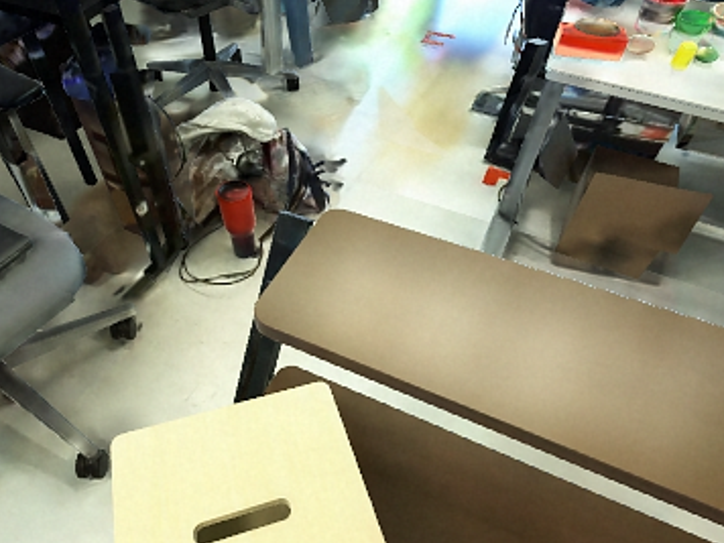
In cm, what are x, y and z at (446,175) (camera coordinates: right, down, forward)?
(30.2, -35.0, 189.9)

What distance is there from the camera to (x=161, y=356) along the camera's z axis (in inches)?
50.15

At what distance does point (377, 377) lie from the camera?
13.41 inches

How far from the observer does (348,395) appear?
1.513ft

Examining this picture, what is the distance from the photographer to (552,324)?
14.83 inches

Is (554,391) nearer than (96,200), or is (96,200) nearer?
(554,391)

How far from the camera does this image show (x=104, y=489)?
102.8 cm

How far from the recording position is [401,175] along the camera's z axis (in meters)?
1.884

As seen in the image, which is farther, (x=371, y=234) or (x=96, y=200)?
(x=96, y=200)

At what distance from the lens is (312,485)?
29.3 cm

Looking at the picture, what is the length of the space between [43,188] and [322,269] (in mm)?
872

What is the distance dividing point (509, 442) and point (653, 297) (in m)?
0.695

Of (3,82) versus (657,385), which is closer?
(657,385)

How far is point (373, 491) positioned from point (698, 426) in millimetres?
230

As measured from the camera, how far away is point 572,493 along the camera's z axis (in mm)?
418

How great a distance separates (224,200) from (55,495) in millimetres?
837

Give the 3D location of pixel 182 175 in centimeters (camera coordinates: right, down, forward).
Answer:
(-67.8, -35.6, 181.0)
